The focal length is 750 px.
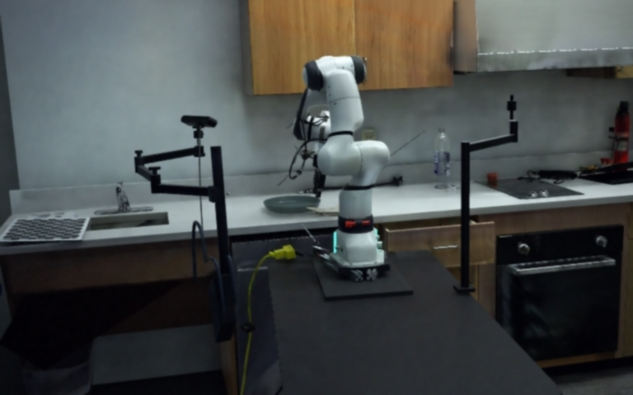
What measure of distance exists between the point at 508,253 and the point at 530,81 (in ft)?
3.389

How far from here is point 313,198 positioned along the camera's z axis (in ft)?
10.842

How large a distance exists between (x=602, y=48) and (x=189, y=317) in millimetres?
2107

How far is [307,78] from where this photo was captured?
255.7 centimetres

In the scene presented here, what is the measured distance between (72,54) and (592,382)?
2770 mm

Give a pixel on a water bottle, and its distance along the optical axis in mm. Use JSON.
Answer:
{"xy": [442, 159], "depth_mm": 3551}

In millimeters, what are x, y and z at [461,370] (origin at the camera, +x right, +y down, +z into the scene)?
(338, 406, 1748)

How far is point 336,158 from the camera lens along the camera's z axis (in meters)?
2.412

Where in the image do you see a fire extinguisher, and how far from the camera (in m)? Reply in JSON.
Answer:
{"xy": [619, 129], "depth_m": 3.812}

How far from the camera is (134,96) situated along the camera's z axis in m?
3.380

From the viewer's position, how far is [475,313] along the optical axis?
6.918 ft

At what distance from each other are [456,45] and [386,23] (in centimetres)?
33.1

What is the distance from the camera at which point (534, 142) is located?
3.852m

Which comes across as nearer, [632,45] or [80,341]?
[80,341]

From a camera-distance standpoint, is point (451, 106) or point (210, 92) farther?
point (451, 106)

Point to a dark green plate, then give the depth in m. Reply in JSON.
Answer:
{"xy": [294, 203], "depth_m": 3.319}

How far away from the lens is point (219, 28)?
3.406 meters

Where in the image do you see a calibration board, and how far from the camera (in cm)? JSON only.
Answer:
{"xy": [44, 232], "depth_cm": 289.7}

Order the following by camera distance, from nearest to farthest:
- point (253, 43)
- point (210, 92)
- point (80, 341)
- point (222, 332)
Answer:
point (222, 332), point (80, 341), point (253, 43), point (210, 92)

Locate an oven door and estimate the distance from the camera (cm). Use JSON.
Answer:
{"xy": [577, 298], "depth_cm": 333.5}

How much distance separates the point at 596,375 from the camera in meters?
3.501

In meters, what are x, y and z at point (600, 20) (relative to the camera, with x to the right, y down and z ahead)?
(1.209, -0.753, 3.184)
